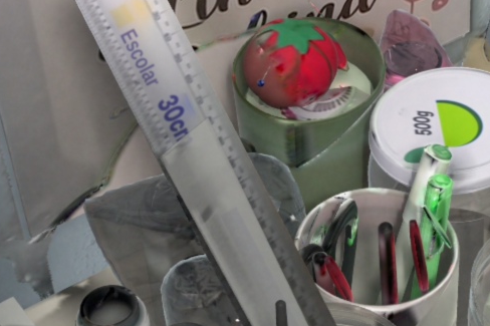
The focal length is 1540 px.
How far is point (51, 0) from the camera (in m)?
0.759
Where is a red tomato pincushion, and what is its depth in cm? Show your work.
Location: (289, 61)
Edges: (257, 30), (324, 94)
Apparent size = sqrt((324 - 257)^2 + (94 - 30)^2) = 93 px
Real size: about 4.8 cm
Depth = focal length * real size / apparent size = 1540 * 4.8 / 93 = 79.5 cm
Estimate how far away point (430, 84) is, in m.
0.795
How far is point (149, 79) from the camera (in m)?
0.648
